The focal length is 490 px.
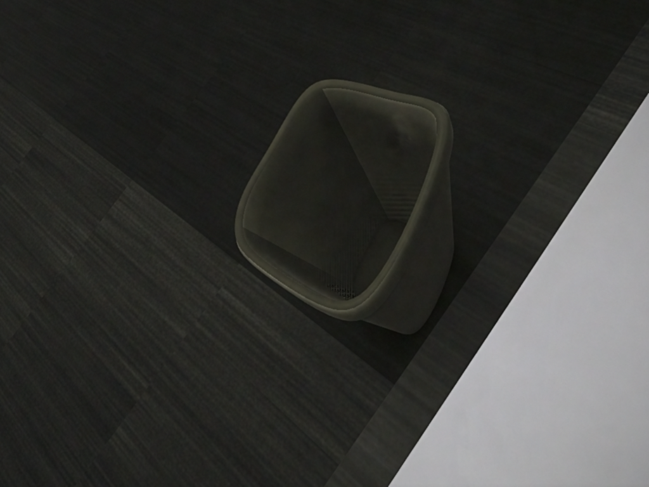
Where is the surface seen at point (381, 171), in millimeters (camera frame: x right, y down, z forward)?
(108, -136, 922)

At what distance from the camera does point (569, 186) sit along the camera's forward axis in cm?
103.6

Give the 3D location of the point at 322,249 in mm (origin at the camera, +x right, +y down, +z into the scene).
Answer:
(-4, 12, 950)

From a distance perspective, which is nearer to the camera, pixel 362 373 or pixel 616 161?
pixel 616 161

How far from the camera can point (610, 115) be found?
3.462ft

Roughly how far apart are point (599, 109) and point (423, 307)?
0.602 m

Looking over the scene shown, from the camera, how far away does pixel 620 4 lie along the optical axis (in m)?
1.132

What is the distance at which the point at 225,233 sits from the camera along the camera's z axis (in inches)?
51.44

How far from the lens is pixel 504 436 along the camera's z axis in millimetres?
270

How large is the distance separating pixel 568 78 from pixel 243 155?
0.836m

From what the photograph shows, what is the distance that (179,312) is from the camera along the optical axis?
50.18 inches

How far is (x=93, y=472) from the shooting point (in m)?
1.207

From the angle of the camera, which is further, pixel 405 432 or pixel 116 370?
pixel 116 370

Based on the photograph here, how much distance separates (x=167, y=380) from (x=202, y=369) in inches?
4.01

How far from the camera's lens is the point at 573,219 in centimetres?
29.4

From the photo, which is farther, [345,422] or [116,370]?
[116,370]

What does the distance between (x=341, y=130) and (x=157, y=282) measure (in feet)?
2.479
